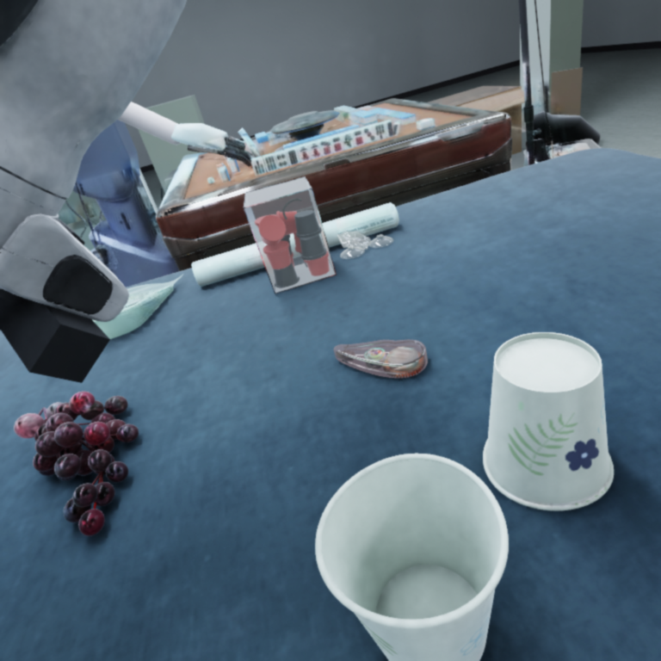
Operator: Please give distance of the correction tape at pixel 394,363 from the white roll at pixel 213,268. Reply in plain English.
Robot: About 360 mm, straight-line.
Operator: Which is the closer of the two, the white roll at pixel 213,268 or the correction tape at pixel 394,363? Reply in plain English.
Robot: That's the correction tape.
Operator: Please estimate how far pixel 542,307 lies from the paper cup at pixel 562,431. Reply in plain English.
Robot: It's about 221 mm.
